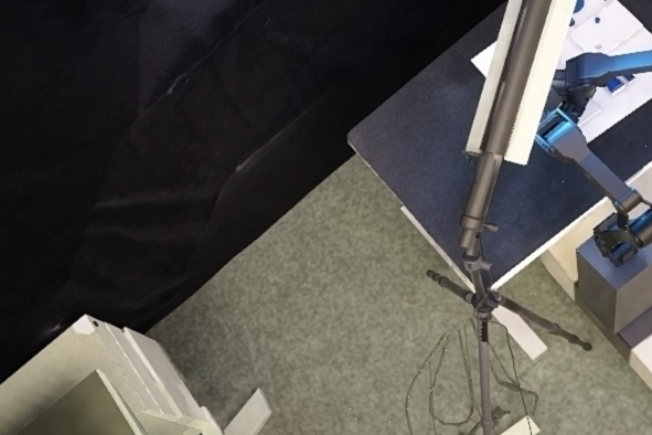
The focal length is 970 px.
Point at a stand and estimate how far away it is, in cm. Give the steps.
Location: (537, 32)
Opposite edges: (470, 132), (530, 151)
Span in pixels = √((530 − 470)² + (151 − 132)²) = 63 px
Physical span ≈ 13.0 cm
Distance from the camera = focal length × physical span ÷ span in pixels = 970 × 13.0 ÷ 63 = 200.2 cm
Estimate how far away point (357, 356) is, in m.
3.41
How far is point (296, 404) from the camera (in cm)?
343.8
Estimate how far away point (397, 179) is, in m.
2.65
